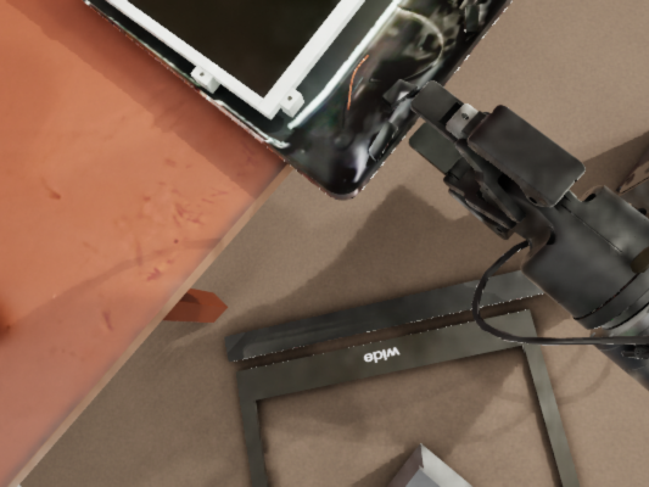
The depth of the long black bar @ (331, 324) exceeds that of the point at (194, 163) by 417 mm.
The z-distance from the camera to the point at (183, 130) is 438 mm.
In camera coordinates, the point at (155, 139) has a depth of 440 mm.
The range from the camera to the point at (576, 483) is 775 mm.
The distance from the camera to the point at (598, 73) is 871 mm.
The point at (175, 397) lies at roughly 889 mm from the camera.
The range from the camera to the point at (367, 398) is 845 mm.
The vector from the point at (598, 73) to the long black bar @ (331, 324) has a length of 571 mm.
